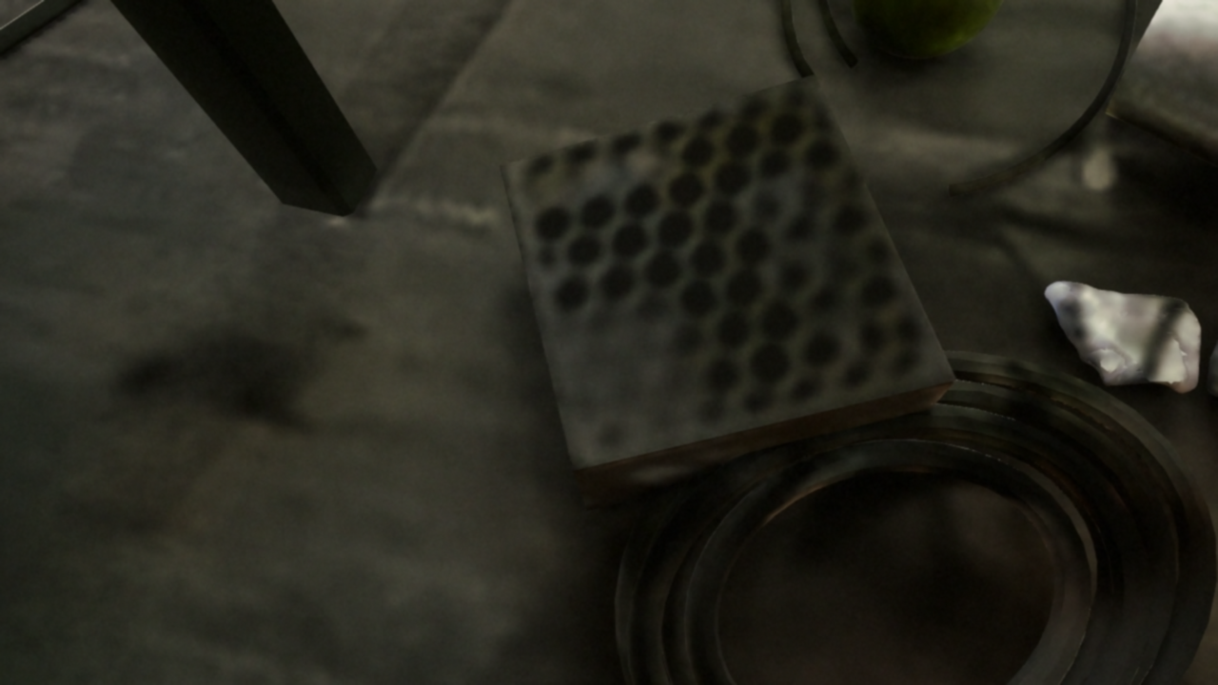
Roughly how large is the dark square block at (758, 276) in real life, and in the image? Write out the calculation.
True size ≈ 13.2 cm
Edges: (541, 340), (891, 238)
Apparent size = √((891 - 541)² + (340 - 238)²) = 365 px
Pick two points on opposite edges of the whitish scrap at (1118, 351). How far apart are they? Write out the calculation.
True size ≈ 3.7 cm
Edges: (1113, 385), (1128, 294)
Apparent size = √((1128 - 1113)² + (385 - 294)²) = 92 px
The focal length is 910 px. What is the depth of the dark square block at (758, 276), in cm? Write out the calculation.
Distance from the camera = focal length × true size / apparent size = 910 × 13.2 / 365 = 32.9 cm
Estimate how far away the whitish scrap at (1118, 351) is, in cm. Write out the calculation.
Distance from the camera = focal length × true size / apparent size = 910 × 3.7 / 92 = 36.6 cm
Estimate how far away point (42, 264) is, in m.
0.440
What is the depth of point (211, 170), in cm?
45.1
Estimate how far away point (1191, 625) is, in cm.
32.2
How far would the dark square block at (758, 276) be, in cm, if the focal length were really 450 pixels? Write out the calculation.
Distance from the camera = focal length × true size / apparent size = 450 × 13.2 / 365 = 16.3 cm
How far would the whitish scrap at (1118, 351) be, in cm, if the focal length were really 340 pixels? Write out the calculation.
Distance from the camera = focal length × true size / apparent size = 340 × 3.7 / 92 = 13.7 cm
